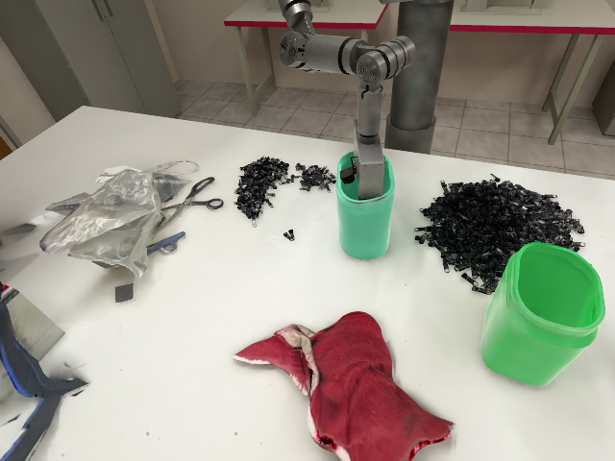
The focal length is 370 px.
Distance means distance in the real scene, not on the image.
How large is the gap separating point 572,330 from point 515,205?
0.467 m

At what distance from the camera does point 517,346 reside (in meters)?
0.553

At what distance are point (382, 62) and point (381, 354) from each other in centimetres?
49.1

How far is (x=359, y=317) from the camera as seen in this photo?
724mm

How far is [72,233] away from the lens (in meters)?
0.739

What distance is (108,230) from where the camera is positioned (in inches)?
29.76

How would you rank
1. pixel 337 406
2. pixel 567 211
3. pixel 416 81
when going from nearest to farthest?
1. pixel 337 406
2. pixel 567 211
3. pixel 416 81

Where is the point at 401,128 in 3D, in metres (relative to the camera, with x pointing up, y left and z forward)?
(0.322, -0.295, 1.159)

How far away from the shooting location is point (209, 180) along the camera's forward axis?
42.61 inches

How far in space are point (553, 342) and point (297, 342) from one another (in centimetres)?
40.5

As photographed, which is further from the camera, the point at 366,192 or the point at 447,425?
the point at 366,192

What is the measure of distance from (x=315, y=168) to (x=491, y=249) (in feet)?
1.717

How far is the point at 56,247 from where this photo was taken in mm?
723

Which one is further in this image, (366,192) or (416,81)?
(416,81)

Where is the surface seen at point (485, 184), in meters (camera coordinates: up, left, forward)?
(0.118, -0.460, 0.951)

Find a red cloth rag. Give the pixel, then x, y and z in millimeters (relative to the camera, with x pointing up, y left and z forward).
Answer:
(355, 362), at (-225, -81, 627)

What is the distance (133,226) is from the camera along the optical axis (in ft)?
2.914

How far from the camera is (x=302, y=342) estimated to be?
27.18 inches
